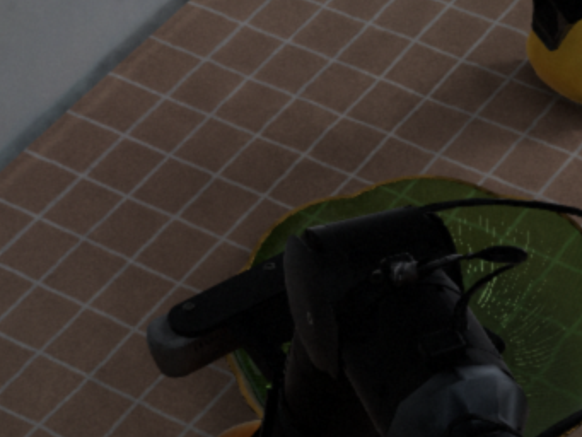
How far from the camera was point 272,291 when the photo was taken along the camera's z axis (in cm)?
101.2

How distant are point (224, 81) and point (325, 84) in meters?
0.07

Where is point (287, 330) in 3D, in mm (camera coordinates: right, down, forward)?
(-2, 52, 1000)

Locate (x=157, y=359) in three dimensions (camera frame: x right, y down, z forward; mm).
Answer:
(-63, 66, 1008)

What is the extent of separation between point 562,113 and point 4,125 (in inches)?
15.14

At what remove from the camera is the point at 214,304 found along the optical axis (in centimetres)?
100.8

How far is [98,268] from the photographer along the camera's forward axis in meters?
1.39

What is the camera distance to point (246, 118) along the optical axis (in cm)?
148.9

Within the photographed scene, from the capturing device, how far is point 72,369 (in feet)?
4.35

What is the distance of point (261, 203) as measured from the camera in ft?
4.68

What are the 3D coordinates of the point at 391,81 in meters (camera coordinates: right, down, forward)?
(0.071, -0.096, 1.512)

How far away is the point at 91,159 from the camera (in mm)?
1466

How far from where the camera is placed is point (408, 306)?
0.84m

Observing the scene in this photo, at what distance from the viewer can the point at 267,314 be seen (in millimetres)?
1004
